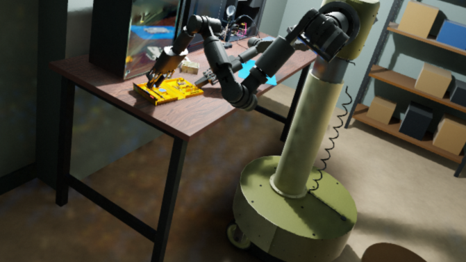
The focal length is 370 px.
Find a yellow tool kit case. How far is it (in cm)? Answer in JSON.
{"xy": [176, 92], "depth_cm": 153.6}
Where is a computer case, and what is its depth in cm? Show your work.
Pixel: (146, 28)
Opposite edges: (91, 23), (180, 30)
Apparent span = sqrt((180 - 91)^2 + (30 - 23)^2) = 89 px
Real span ≈ 38.9 cm
Distance = focal length * real span / apparent span = 370 * 38.9 / 89 = 161.7 cm
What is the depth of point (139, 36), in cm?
149.3
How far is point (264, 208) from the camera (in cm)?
163.1
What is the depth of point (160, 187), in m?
2.077
